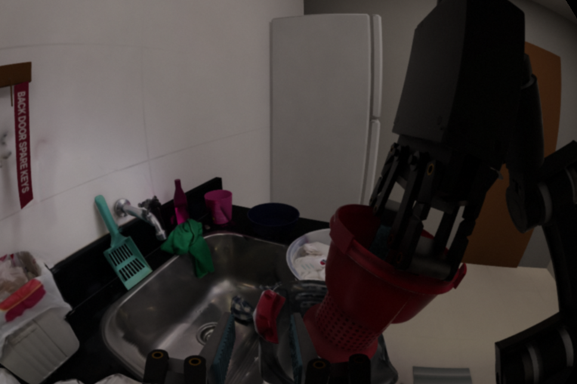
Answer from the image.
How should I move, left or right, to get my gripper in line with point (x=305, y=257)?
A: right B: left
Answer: A
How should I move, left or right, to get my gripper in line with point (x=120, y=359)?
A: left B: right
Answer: A
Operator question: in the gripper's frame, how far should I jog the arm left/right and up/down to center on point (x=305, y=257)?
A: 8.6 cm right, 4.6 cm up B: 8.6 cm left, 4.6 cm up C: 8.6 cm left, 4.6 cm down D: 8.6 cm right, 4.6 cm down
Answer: D
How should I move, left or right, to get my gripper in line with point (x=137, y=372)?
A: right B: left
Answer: B
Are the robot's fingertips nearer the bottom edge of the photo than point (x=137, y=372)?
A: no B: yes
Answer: A
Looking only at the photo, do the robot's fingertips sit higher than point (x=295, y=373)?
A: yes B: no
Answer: A
